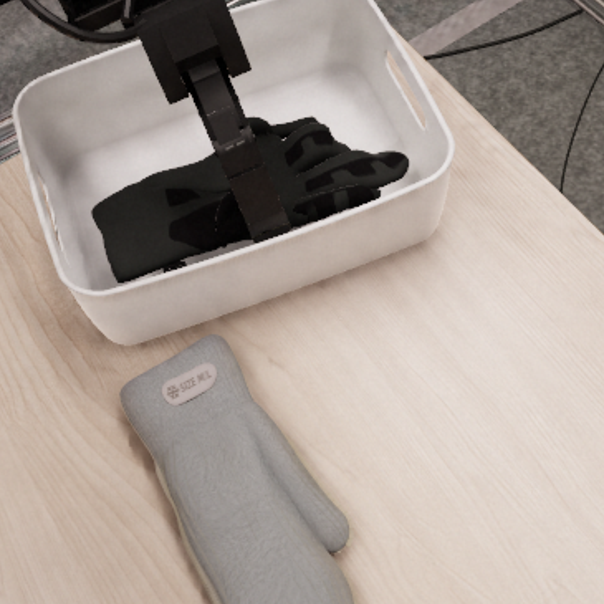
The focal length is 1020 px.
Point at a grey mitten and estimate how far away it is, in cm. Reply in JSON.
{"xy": [265, 548], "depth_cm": 60.6}
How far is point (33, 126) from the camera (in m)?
0.76
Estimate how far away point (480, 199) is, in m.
0.75
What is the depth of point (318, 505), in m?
0.63
